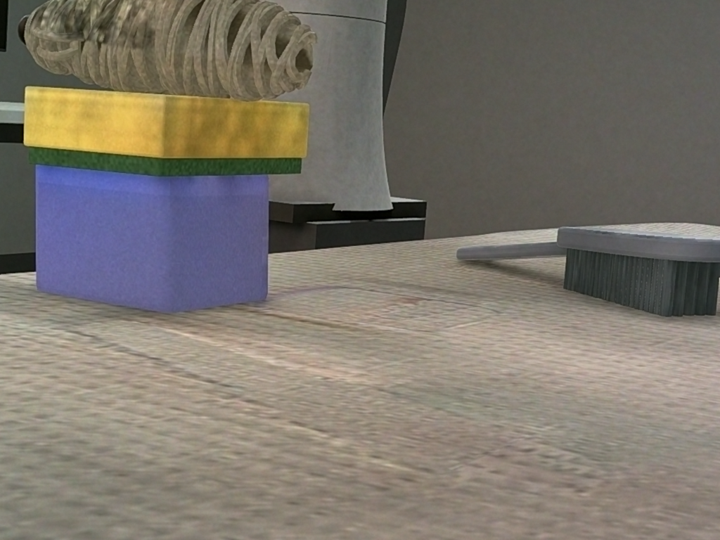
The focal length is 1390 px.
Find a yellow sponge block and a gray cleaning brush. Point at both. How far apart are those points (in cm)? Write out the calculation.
Yellow sponge block: at (127, 133), depth ≈ 51.1 cm
Gray cleaning brush: at (655, 261), depth ≈ 61.7 cm
Offset in the image plane ≈ 22.2 cm
Depth offset = 61.7 - 51.1 = 10.6 cm
Total distance = √(offset in the image plane² + depth offset²) = √(22.2² + 10.6²) = 24.6 cm
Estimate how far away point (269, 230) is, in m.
0.999
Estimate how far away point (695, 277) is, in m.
0.618
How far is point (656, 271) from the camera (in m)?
0.617
